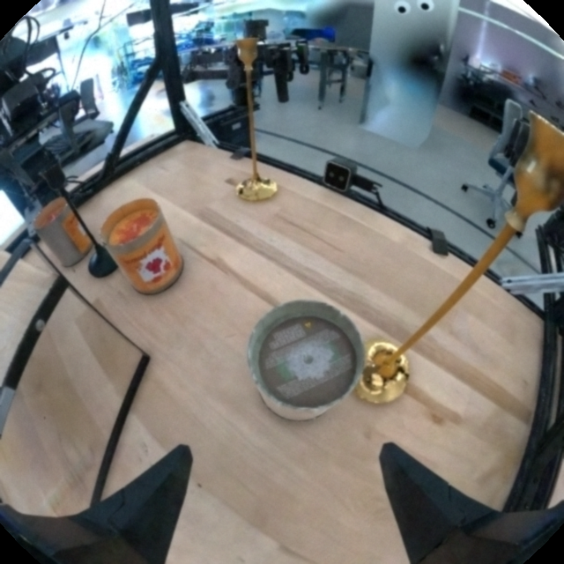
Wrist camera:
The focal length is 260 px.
- How far left/right must the TCP travel to sit in line with the orange candle near [161, 263]?
A: left: 5.3in B: right: 5.3in
- A
- Distance of the black candle stick holder near [56, 180] from the gripper fingertips?
A: 8.2in B: 5.2in C: 13.1in
- C
- Looking at the image, how far left or right of the fingertips is the candle near [257, 338]?
- Left: 0.8in
- To aim at the spot at [322, 530], where should the TCP go, across and up or down?
A: right: 1.3in, down: 5.9in B: left: 1.3in, up: 5.9in C: right: 1.3in, up: 5.9in D: left: 1.3in, down: 5.9in
- A
- In the left-right direction, how far is the stand near [35, 300] from the fingers?
A: left: 6.1in B: right: 6.1in
- A
